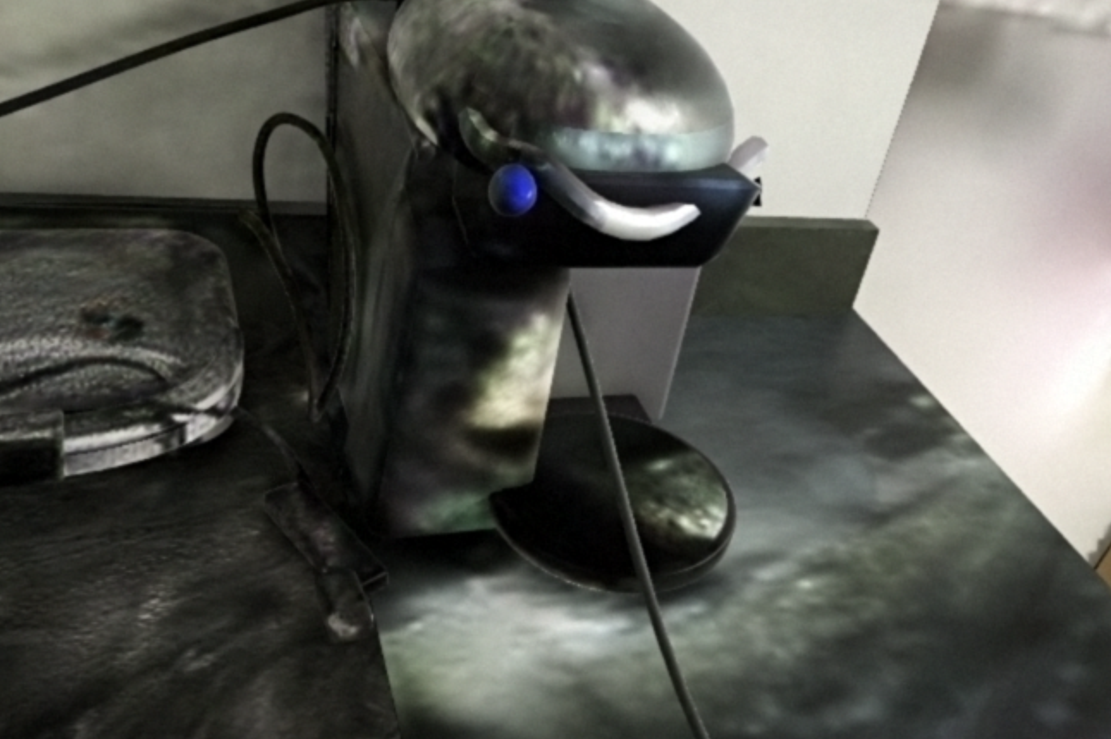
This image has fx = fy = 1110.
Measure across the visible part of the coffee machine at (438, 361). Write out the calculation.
True span ≈ 12.1 cm
Edge pixels: (364, 347), (550, 383)
Span in pixels = √((550 − 364)² + (383 − 347)²) = 189 px
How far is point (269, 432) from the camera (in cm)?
73.6
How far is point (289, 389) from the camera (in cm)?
82.0
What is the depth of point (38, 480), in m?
0.62
